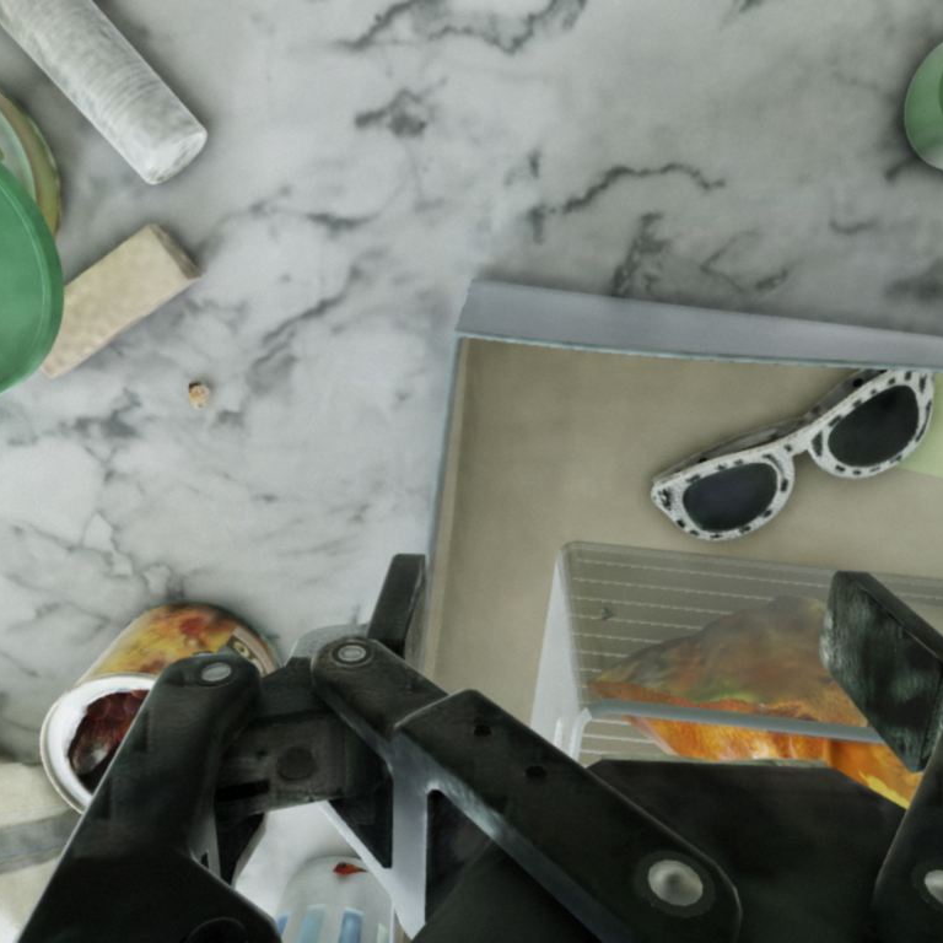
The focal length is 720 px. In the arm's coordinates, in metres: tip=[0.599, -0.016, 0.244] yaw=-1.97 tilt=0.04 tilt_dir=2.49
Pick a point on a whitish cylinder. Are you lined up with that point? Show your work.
Whitish cylinder: pixel (107, 93)
Spot straight below the gripper: (560, 406)
Error right in the picture ≈ -0.168 m
Error up in the picture ≈ 0.110 m
Picture right, in the arm's axes = (cos(yaw), sin(yaw)) = (cos(-1.97), sin(-1.97)) = (-0.389, -0.921)
Picture up, in the arm's axes = (-sin(yaw), cos(yaw)) = (0.921, -0.389)
Move = error right * picture right + error up * picture up = -0.168 * (-0.389, -0.921) + 0.110 * (0.921, -0.389) = (0.167, 0.112) m
Goal = tip + move = (0.599, -0.016) + (0.167, 0.112) = (0.766, 0.096) m
Length of the move = sqrt(0.167^2 + 0.112^2) = 0.201 m
Lined up (within 0.02 m)? 0.201 >= 0.02, so no
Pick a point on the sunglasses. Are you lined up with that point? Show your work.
Sunglasses: pixel (842, 441)
Spot straight below the gripper: (560, 406)
Error right in the picture ≈ 0.114 m
Error up in the picture ≈ -0.004 m
Picture right, in the arm's axes = (cos(yaw), sin(yaw)) = (cos(-1.97), sin(-1.97)) = (-0.389, -0.921)
Picture up, in the arm's axes = (-sin(yaw), cos(yaw)) = (0.921, -0.389)
Move = error right * picture right + error up * picture up = 0.114 * (-0.389, -0.921) + (-0.004) * (0.921, -0.389) = (-0.048, -0.103) m
Goal = tip + move = (0.599, -0.016) + (-0.048, -0.103) = (0.551, -0.119) m
Length of the move = sqrt((-0.048)^2 + (-0.103)^2) = 0.114 m
Lined up (within 0.02 m)? 0.114 >= 0.02, so no
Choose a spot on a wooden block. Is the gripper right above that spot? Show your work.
Wooden block: pixel (150, 280)
Spot straight below the gripper: (560, 406)
Error right in the picture ≈ -0.167 m
Error up in the picture ≈ 0.047 m
Picture right, in the arm's axes = (cos(yaw), sin(yaw)) = (cos(-1.97), sin(-1.97)) = (-0.389, -0.921)
Picture up, in the arm's axes = (-sin(yaw), cos(yaw)) = (0.921, -0.389)
Move = error right * picture right + error up * picture up = -0.167 * (-0.389, -0.921) + 0.047 * (0.921, -0.389) = (0.108, 0.136) m
Goal = tip + move = (0.599, -0.016) + (0.108, 0.136) = (0.707, 0.120) m
Length of the move = sqrt(0.108^2 + 0.136^2) = 0.174 m
Lined up (within 0.02 m)? 0.174 >= 0.02, so no
